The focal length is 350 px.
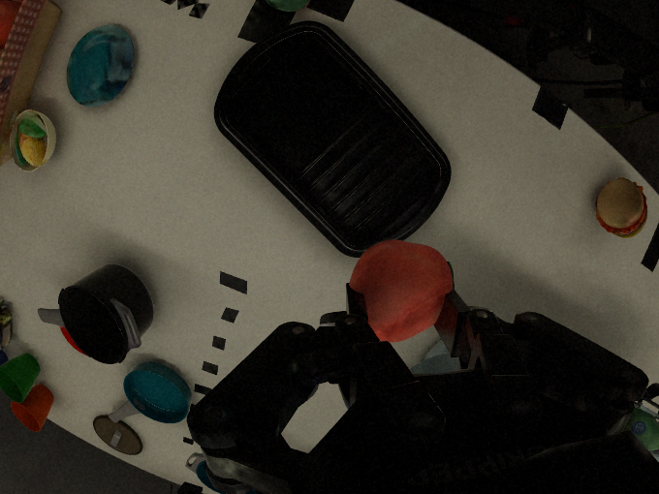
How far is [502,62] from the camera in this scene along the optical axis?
13.17 inches

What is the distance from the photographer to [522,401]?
0.070 metres

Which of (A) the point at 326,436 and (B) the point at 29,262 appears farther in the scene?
(B) the point at 29,262

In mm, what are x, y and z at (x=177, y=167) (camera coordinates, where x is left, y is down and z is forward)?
(176, -93, 375)

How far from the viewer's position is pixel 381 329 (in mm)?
155

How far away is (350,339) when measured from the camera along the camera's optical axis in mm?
111

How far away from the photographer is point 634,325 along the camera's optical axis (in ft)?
1.501

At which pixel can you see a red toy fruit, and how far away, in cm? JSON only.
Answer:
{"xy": [409, 276], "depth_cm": 14.2}

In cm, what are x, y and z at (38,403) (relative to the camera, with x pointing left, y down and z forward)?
(54.9, 29.2, 45.2)

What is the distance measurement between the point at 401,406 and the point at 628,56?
1.809 feet

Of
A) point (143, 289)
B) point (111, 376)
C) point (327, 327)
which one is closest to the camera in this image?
point (327, 327)

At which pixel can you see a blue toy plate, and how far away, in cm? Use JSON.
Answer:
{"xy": [90, 83], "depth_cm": 33.1}

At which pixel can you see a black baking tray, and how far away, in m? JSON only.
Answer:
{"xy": [308, 132], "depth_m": 0.362}

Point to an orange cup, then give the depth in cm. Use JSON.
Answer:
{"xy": [41, 397], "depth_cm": 46.7}

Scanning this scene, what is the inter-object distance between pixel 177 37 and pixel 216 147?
143 millimetres

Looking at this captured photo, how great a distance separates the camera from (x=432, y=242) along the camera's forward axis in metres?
0.406

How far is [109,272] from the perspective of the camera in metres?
0.370

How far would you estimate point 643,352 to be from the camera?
480mm

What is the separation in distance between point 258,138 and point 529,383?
0.351 m

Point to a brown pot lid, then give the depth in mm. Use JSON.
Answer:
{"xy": [122, 442], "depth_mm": 523}

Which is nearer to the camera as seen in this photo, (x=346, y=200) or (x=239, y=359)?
(x=346, y=200)

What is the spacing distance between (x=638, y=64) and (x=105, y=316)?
33.31 inches

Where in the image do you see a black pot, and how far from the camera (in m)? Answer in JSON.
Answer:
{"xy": [119, 316], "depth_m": 0.341}
